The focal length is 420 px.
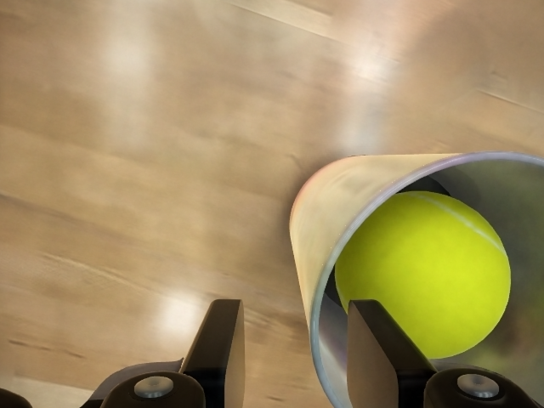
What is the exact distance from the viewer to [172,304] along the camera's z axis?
0.245m

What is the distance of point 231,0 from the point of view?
8.29 inches

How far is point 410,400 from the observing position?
5.8 centimetres

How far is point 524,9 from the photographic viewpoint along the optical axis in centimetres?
22.5

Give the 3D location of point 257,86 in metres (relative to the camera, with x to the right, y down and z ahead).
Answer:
(-0.007, -0.062, 0.221)

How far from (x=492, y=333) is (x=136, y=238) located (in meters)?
0.179

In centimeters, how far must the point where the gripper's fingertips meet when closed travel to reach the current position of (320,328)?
7.8

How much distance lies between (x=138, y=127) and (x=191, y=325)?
118mm

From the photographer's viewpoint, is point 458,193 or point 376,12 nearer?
point 458,193

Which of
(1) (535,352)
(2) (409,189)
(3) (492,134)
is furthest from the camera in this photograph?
(3) (492,134)

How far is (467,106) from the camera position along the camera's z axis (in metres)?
0.235

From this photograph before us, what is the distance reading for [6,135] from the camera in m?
0.215

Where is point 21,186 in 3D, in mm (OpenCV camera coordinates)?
(-131, -9, 221)

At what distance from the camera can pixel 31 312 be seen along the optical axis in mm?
238

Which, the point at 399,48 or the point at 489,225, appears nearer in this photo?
the point at 489,225

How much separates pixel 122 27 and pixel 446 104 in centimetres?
17.5

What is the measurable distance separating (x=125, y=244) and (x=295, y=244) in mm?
101

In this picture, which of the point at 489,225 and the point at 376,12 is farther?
the point at 376,12

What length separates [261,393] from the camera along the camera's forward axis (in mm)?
265

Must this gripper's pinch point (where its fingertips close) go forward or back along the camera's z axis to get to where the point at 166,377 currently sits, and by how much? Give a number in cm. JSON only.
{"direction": "back", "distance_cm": 4.4}

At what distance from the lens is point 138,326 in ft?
0.808

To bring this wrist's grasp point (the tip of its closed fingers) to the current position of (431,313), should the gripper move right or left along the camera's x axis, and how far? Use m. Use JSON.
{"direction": "right", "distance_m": 0.046}

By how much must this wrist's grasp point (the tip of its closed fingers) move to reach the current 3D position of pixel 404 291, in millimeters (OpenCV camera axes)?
(38, -3, 41)

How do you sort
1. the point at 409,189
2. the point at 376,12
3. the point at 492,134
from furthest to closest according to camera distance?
the point at 492,134
the point at 376,12
the point at 409,189

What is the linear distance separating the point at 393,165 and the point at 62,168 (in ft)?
0.561

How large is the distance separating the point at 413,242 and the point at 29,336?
220 mm

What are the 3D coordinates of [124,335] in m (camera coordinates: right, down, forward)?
(-0.086, 0.077, 0.247)
